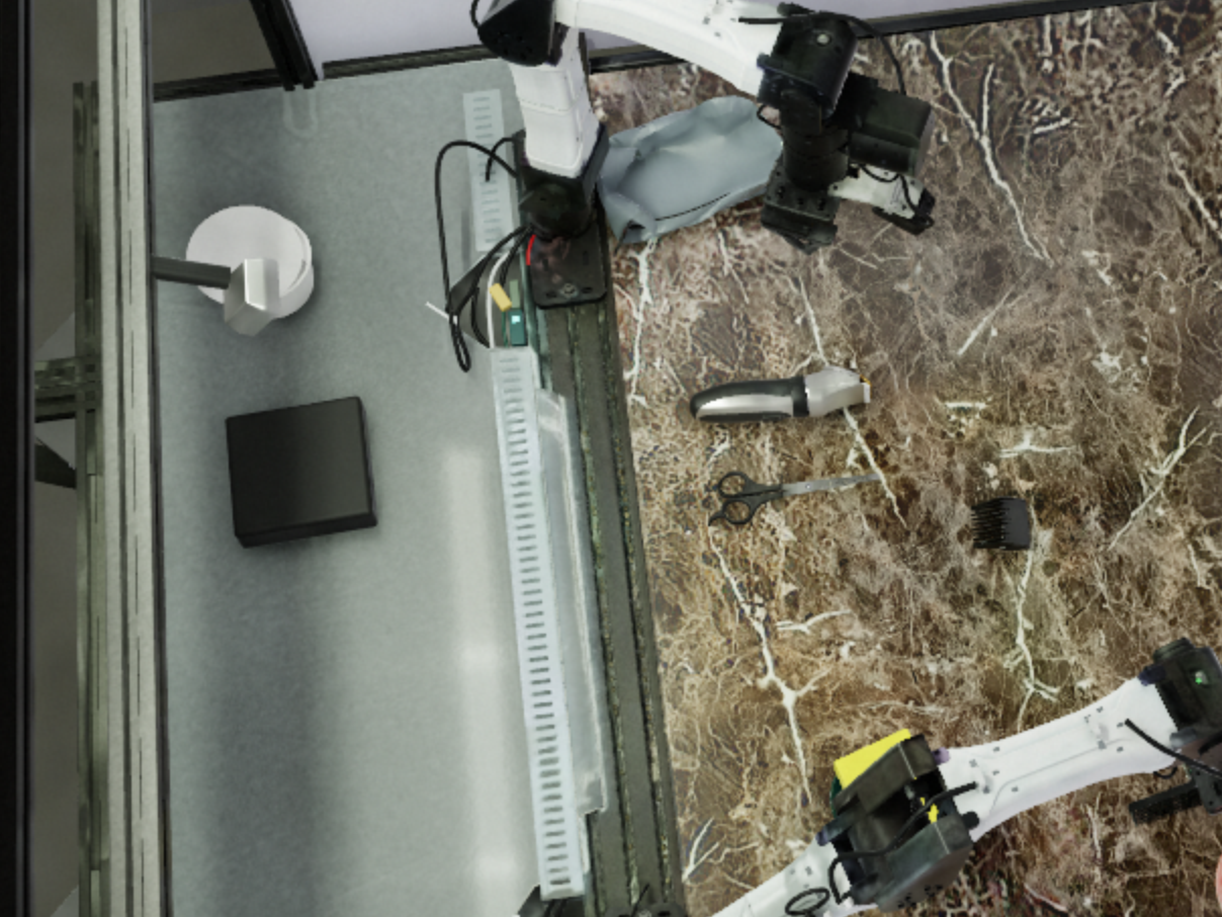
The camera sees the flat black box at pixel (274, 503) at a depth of 2.20 m.
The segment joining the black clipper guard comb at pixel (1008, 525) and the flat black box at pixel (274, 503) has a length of 0.68 m.
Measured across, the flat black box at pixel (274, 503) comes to 0.13 m.
